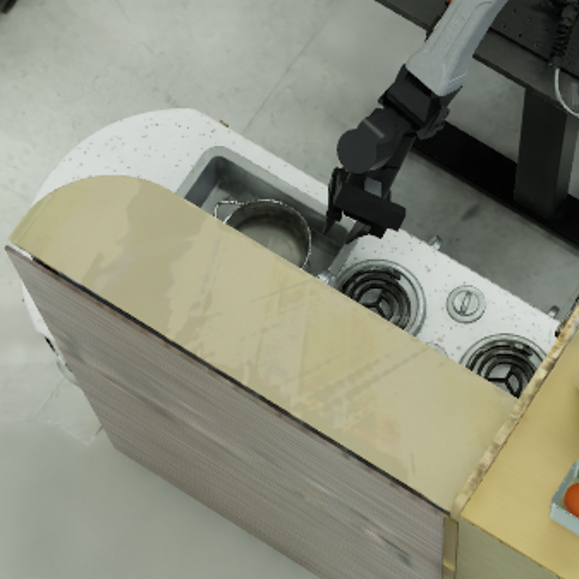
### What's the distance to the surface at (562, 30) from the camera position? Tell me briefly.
Maybe 2.99 metres.

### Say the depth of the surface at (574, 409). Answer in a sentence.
I'd estimate 2.57 metres.

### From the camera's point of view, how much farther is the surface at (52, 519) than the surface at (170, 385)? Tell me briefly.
Looks like 0.75 metres.

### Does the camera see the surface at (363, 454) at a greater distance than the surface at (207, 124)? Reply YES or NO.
NO

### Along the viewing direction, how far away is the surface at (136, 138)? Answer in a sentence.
It's roughly 3.18 metres from the lens.

